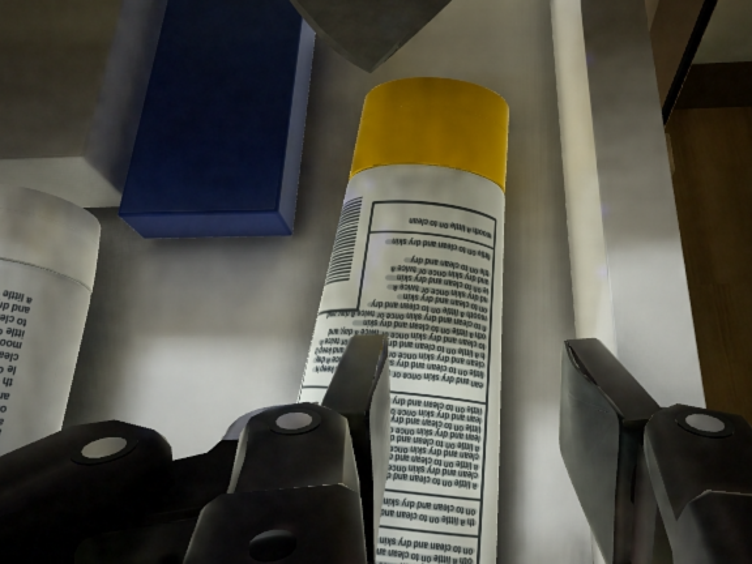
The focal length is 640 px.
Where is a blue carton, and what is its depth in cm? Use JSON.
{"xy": [197, 183], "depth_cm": 18.9}
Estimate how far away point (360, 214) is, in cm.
16.7
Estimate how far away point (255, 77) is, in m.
0.202
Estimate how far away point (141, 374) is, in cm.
18.6
